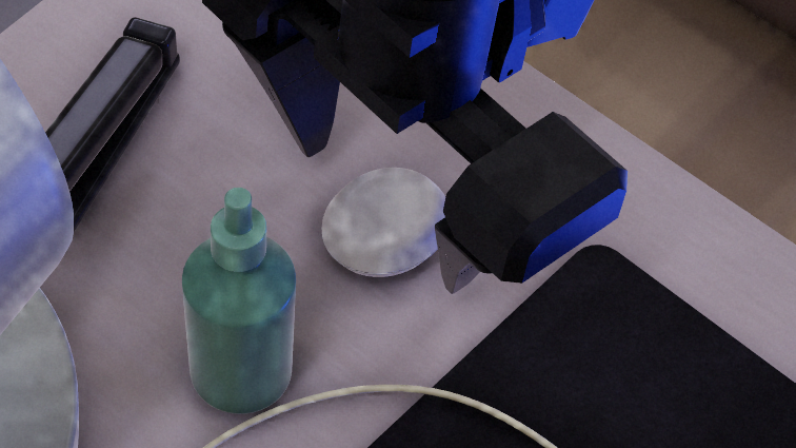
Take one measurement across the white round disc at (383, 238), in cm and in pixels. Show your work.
True size ≈ 4.8 cm
Endpoints: (383, 167), (383, 277)
Size in the image = 277 - 167 = 110 px
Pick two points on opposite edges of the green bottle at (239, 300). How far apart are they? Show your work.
True size ≈ 4.3 cm
Endpoints: (183, 300), (294, 300)
Size in the image = 294 - 183 = 111 px
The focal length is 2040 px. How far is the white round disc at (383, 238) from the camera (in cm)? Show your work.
Depth = focal length · true size / size in the image = 2040 · 4.8 / 110 = 89.0 cm
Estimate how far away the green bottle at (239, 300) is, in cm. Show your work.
Depth = focal length · true size / size in the image = 2040 · 4.3 / 111 = 79.0 cm
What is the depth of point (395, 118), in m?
0.76
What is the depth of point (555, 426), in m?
0.82
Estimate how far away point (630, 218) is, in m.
0.88
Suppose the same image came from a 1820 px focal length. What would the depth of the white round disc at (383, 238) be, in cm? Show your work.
Depth = focal length · true size / size in the image = 1820 · 4.8 / 110 = 79.4 cm
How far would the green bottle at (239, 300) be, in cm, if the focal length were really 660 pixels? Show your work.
Depth = focal length · true size / size in the image = 660 · 4.3 / 111 = 25.6 cm
